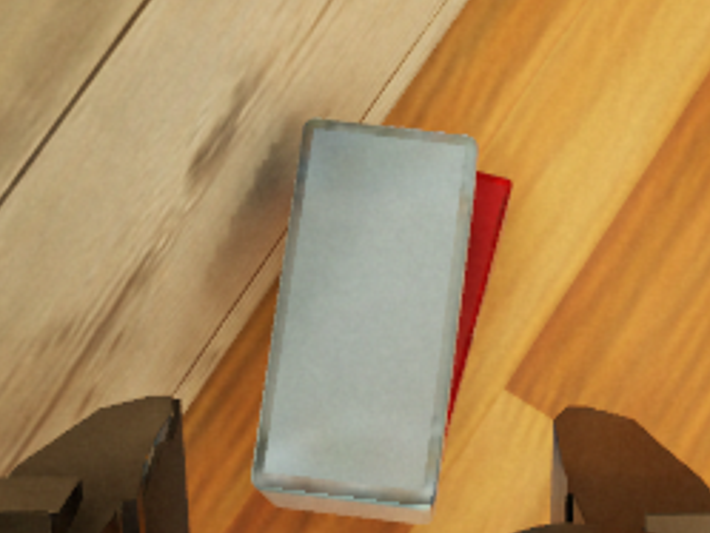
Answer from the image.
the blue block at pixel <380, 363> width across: 2.8 cm.
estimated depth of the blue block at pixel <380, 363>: 21.1 cm.
